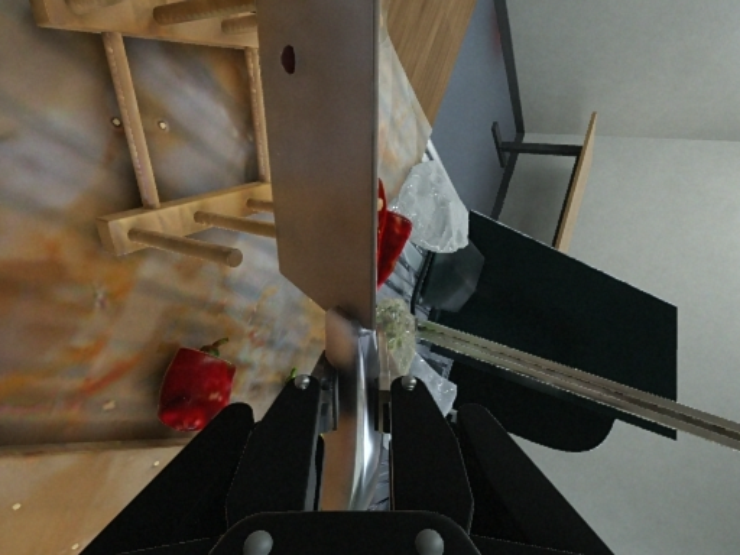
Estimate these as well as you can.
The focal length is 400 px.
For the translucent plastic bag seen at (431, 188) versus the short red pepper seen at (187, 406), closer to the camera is the short red pepper.
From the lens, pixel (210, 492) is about 0.097m away.
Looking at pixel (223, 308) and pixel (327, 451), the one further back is pixel (223, 308).
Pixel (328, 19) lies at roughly 0.111m from the camera.
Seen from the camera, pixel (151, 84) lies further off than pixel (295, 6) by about 0.114m.
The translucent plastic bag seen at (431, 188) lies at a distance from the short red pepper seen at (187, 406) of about 0.393m.
